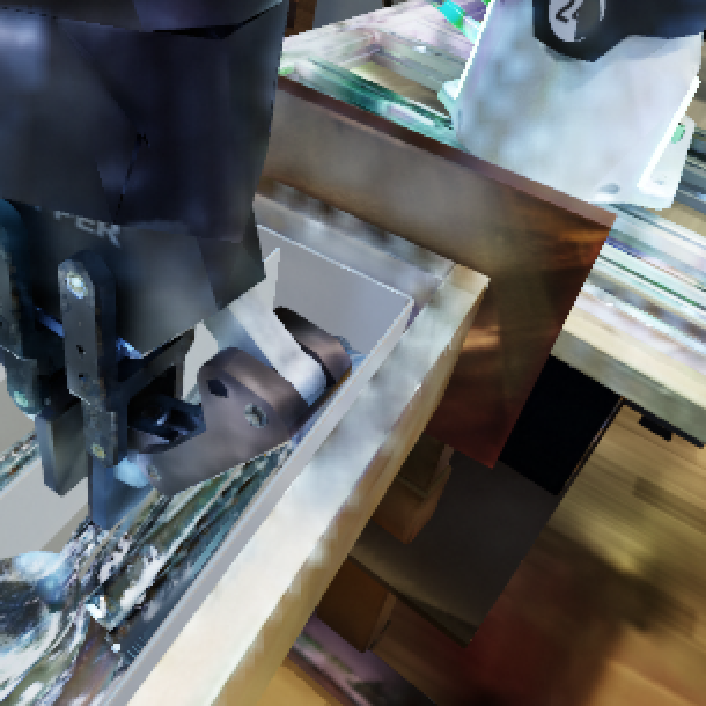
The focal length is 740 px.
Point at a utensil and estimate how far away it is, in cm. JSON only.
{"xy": [119, 589], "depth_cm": 23.8}
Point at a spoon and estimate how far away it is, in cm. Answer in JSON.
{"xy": [5, 614], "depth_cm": 22.4}
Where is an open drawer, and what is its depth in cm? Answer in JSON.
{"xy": [521, 271], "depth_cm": 33.1}
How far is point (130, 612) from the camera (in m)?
0.235
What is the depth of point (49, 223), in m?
0.157
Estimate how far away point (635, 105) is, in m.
0.447
